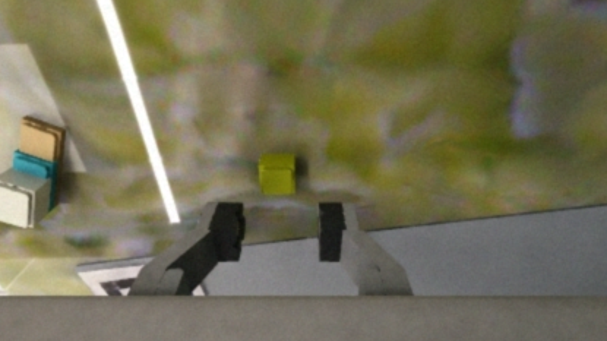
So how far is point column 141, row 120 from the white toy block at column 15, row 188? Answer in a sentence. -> The vector from point column 141, row 120 to the white toy block at column 15, row 188 has a length of 2.3 inches.
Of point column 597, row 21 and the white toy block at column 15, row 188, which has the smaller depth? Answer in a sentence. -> Out of point column 597, row 21 and the white toy block at column 15, row 188, closest to the camera is point column 597, row 21.
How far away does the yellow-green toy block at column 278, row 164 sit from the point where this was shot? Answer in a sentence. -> In this image, the depth of the yellow-green toy block at column 278, row 164 is roughly 5.1 inches.
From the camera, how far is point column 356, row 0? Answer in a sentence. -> The camera sees point column 356, row 0 at a depth of 3.9 inches.
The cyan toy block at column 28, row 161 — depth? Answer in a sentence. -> The distance between the camera and the cyan toy block at column 28, row 161 comes out to 5.0 inches.
